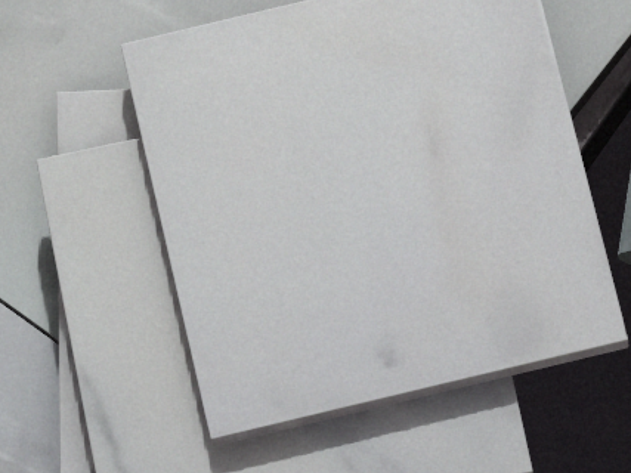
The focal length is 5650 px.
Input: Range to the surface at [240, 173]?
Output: 2.00 m.
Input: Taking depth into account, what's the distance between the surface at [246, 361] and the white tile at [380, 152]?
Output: 0.09 m.
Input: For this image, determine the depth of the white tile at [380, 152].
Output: 2.00 m.
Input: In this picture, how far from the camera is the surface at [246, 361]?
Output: 1.98 m.
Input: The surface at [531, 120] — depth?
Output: 2.00 m.
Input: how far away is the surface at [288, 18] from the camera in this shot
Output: 2.02 m.
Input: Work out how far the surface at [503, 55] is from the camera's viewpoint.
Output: 2.01 m.
